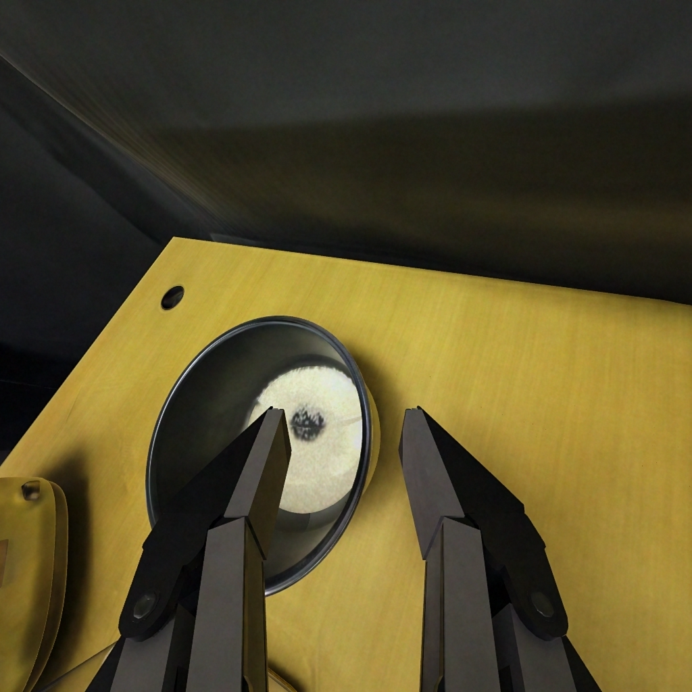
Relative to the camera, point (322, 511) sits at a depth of 231 millimeters.
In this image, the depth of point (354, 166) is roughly 192 millimeters.
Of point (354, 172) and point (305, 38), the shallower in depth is point (305, 38).
